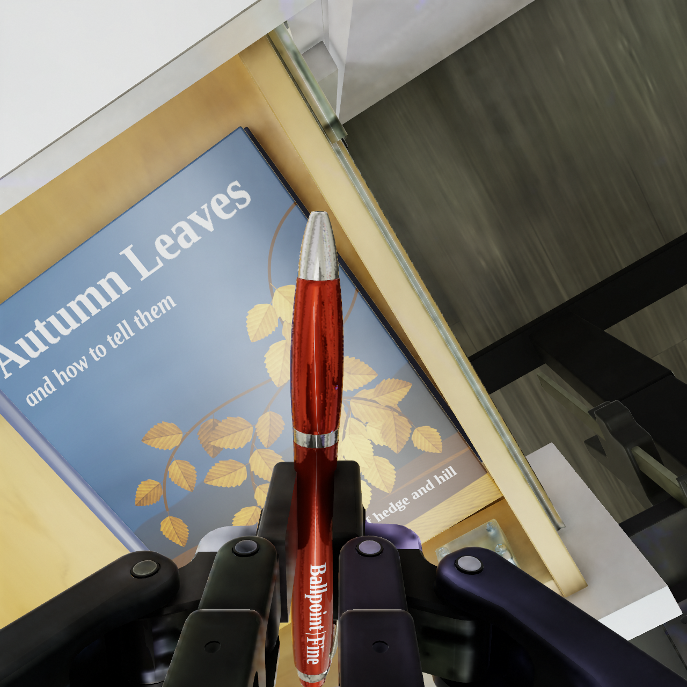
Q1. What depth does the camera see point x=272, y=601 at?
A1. It's roughly 12.3 cm from the lens.

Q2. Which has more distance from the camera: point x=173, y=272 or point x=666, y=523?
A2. Point x=666, y=523, by depth.

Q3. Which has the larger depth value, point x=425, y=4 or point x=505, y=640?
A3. The more distant is point x=425, y=4.

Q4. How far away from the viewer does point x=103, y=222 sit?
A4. Close to 33.9 cm.

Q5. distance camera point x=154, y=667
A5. It's about 11.5 cm away.

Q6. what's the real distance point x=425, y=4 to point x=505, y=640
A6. ~32.3 cm

